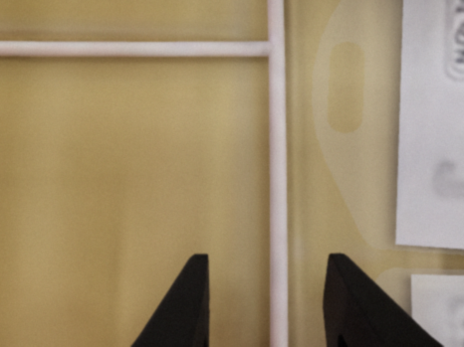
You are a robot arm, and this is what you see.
pixel x=126, y=320 left/right of gripper - left
sideways alignment to pixel x=29, y=89 - 6.0 cm to the left
pixel x=126, y=320 along-axis offset from the fingertips - 1.6 cm
TCP to pixel x=29, y=89 along tool axis - 5.5 cm
pixel x=250, y=64 z distance from camera - 14.8 cm
